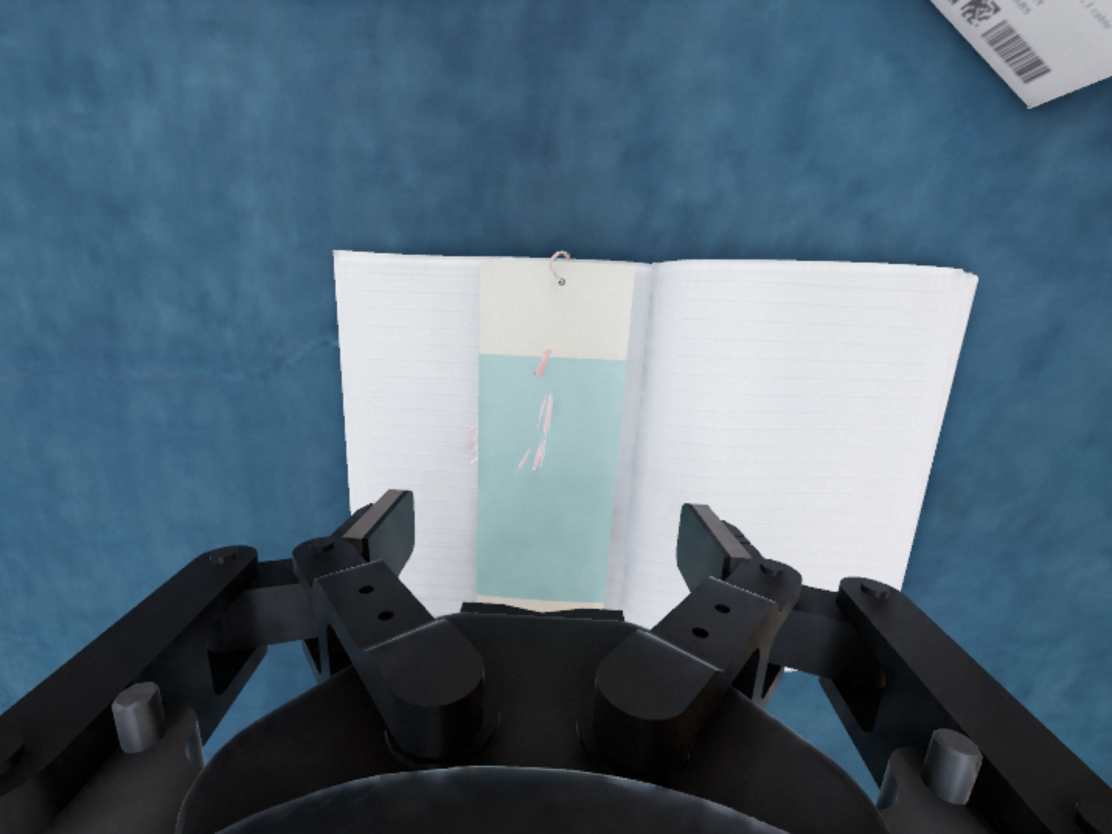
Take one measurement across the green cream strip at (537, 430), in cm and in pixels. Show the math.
Real size ≈ 7.1 cm
Edges: (475, 424), (619, 438)
Size in pixels = √((619 - 475)² + (438 - 424)²) = 145 px
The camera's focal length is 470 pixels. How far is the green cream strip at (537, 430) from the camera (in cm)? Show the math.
Distance from the camera = focal length × real size / size in pixels = 470 × 7.1 / 145 = 23.0 cm
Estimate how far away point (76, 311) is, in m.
0.23
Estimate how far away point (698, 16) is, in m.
0.20
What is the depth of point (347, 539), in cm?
11.0
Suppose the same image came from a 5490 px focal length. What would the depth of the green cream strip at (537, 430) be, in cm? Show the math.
Distance from the camera = focal length × real size / size in pixels = 5490 × 7.1 / 145 = 268.8 cm
